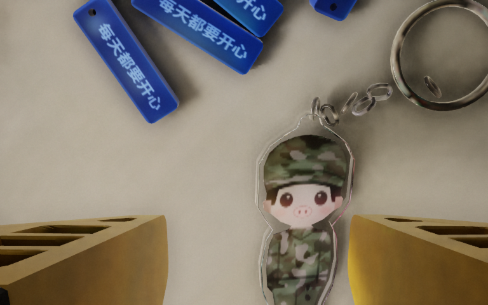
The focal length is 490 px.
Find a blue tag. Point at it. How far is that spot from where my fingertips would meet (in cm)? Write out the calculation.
Where the fingertips would meet: at (255, 241), depth ≈ 10.0 cm
Blue tag: at (154, 107), depth ≈ 11.3 cm
Ahead = object depth - fingertip depth = 11.3 - 10.0 = 1.3 cm
Right of the fingertips ≈ -2.3 cm
Down from the fingertips ≈ -2.8 cm
Total distance = √(ahead² + right² + down²) = √(1.3² + (-2.3)² + (-2.8)²) = 3.8 cm
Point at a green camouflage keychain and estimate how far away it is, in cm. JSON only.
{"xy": [291, 262], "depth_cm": 12.4}
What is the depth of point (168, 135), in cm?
11.9
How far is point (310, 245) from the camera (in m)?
0.123
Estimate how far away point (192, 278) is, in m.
0.132
